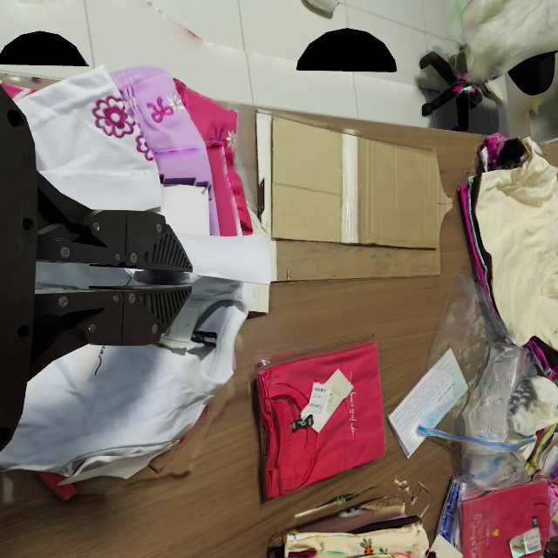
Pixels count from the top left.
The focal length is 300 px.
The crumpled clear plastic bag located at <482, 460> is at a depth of 0.607 meters.
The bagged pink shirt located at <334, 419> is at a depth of 0.474 meters.
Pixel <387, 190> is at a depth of 0.556 meters.
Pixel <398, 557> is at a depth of 0.397 meters.
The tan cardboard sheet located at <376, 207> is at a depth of 0.543 meters.
